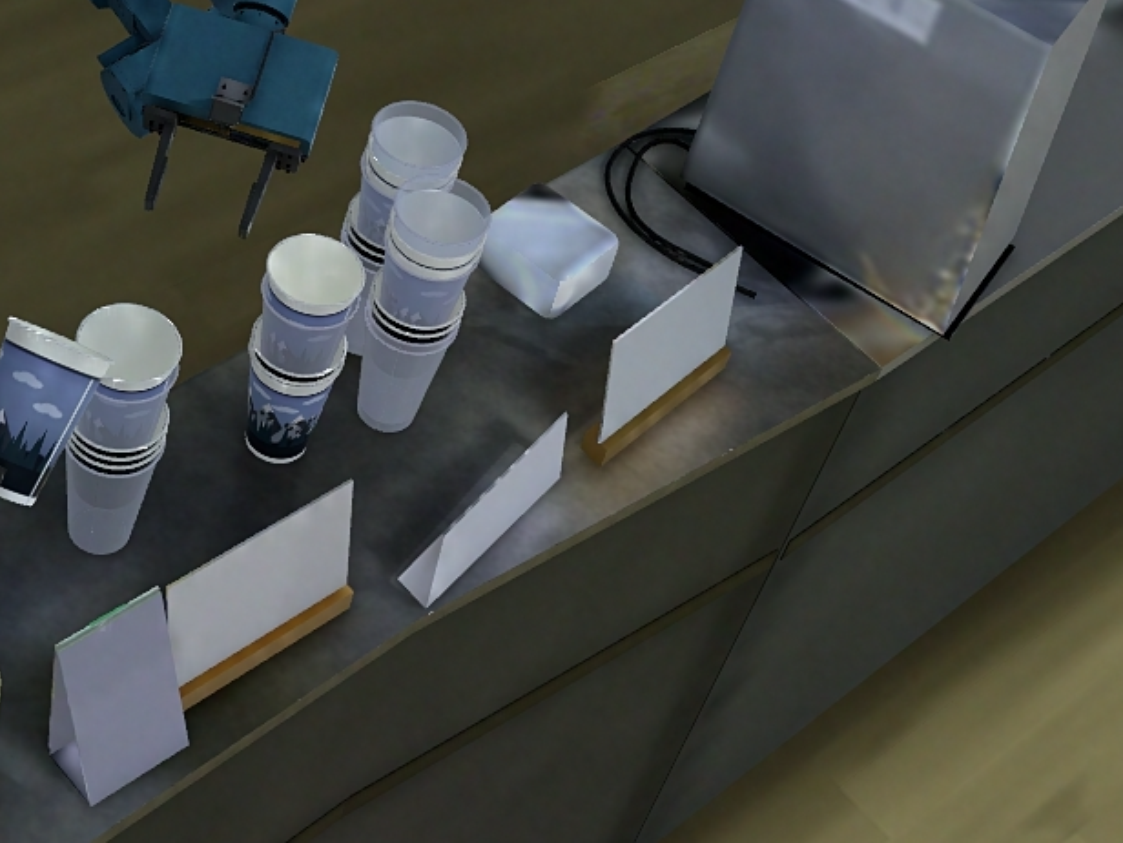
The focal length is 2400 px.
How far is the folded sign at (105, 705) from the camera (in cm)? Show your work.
Actual span ≈ 12.5 cm
Opposite edges: (49, 741), (174, 662)
Span in the image = √((174 − 49)² + (741 − 662)²) = 148 px
Distance from the camera = focal length × actual span ÷ span in the image = 2400 × 12.5 ÷ 148 = 202.7 cm
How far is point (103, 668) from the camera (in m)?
2.00
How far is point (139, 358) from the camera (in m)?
2.11
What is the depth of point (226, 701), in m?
2.13
